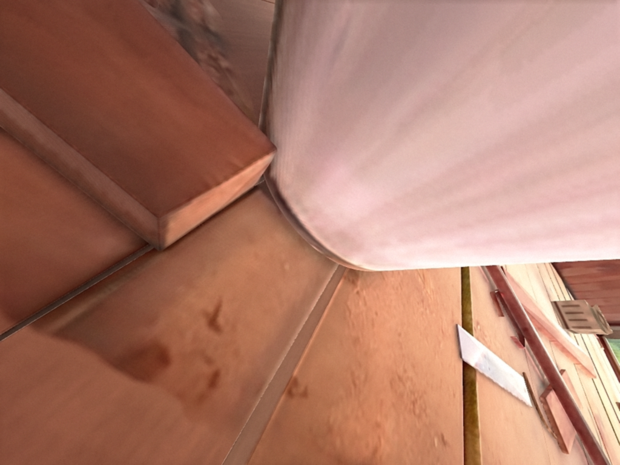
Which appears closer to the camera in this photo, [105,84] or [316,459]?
[105,84]

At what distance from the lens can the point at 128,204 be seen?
7.1 cm

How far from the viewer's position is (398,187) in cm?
6.9

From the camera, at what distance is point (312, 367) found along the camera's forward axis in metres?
0.123

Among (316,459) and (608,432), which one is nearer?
(316,459)

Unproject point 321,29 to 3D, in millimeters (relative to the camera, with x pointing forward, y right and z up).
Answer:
(60, 3, 63)

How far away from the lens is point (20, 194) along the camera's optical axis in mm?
79

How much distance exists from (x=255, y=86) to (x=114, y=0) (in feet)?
0.371

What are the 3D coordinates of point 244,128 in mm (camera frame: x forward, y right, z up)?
(102, -34, 54)

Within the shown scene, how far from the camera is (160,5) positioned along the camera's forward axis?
0.154m

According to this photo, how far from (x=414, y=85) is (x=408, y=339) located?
0.205m

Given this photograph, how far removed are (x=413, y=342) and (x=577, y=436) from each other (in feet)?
1.680

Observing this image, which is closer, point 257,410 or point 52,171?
point 52,171

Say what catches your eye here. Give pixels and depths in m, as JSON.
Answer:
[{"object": "long dark stick", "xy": [567, 396], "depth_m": 0.336}, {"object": "short board", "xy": [558, 422], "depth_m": 0.307}, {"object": "bent reddish strip", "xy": [518, 342], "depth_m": 0.337}, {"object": "flat metal strip", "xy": [490, 361], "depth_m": 0.259}]

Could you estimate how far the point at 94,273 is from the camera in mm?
83

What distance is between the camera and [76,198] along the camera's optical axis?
0.088 meters

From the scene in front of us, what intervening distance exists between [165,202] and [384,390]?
18.7 centimetres

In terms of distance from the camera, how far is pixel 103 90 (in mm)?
70
